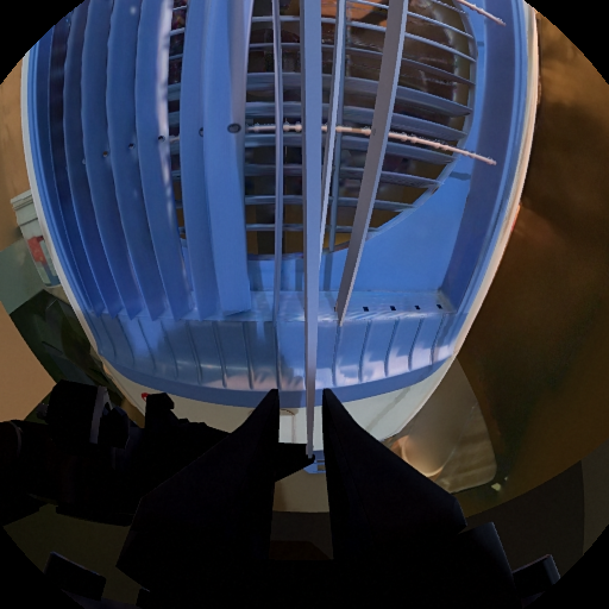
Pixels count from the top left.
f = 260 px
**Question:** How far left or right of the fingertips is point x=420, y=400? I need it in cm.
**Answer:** 18.4 centimetres to the right

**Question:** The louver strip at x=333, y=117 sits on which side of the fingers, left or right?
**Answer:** right

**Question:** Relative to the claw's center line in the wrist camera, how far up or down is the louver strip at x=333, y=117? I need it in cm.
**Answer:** 12.7 centimetres up

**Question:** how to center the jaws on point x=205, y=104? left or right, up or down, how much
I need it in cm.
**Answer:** 6.2 centimetres to the left; 15.0 centimetres up

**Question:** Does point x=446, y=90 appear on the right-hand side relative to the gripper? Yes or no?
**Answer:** yes

